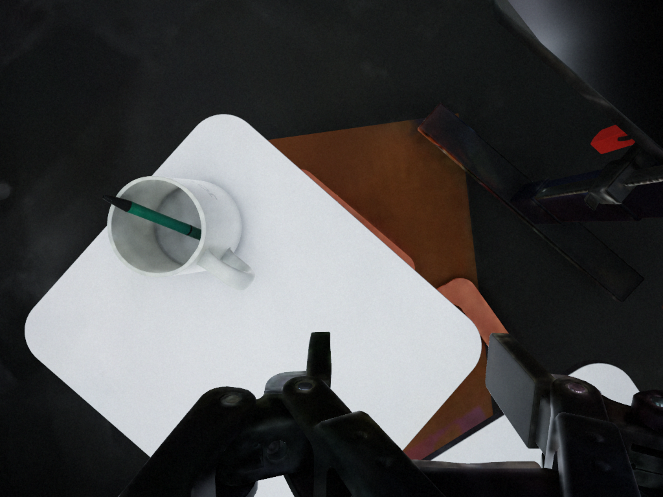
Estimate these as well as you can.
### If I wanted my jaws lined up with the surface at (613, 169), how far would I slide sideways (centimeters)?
right by 23.5

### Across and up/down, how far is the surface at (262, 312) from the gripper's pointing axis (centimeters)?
left by 10.0, down by 9.9

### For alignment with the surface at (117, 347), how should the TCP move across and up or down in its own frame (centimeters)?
left by 26.3, down by 14.1

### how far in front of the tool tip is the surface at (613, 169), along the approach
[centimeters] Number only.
25.7

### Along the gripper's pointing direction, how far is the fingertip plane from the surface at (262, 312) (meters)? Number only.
0.312

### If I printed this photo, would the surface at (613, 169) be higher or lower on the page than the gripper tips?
higher

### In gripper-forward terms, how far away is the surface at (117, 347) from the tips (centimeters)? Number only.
31.3

